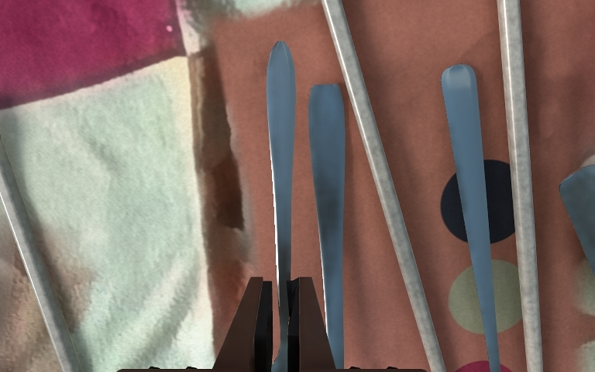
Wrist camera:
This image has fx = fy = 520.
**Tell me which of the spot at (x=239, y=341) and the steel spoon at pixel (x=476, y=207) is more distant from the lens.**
steel spoon at pixel (x=476, y=207)

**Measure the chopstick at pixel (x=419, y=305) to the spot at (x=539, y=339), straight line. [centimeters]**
5.5

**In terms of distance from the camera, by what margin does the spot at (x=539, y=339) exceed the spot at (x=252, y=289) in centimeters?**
6.4

